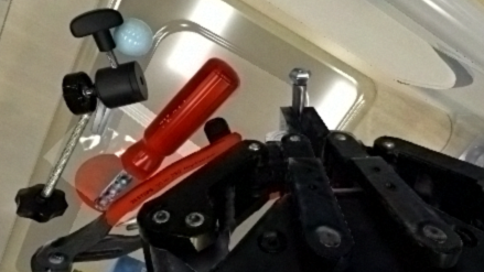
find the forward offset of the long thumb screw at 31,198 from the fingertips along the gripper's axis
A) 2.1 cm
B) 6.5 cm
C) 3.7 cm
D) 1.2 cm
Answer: C)
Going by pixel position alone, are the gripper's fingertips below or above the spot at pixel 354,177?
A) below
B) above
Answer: B)
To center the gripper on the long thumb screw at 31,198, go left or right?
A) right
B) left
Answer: B)
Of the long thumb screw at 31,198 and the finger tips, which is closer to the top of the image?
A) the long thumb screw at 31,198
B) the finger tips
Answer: B)
